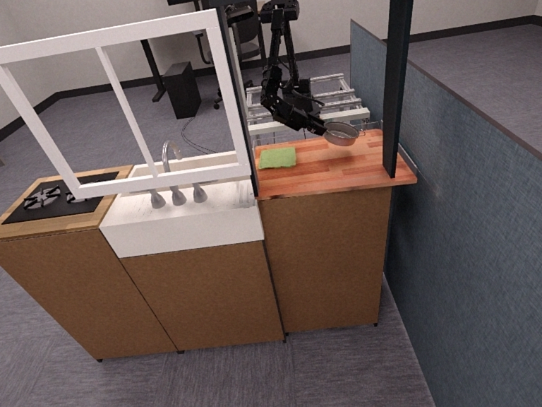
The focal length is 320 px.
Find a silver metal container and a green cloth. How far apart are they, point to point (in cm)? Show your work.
Silver metal container: at (335, 128), depth ~ 92.6 cm
Green cloth: at (284, 156), depth ~ 93.7 cm
Offset across the image ~ 16.6 cm
Depth offset = 93.7 - 92.6 = 1.1 cm
Total distance = sqrt(offset across the image**2 + depth offset**2) = sqrt(16.6**2 + 1.1**2) = 16.6 cm
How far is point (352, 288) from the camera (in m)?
1.055
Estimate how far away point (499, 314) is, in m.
0.590
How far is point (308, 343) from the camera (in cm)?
119.6
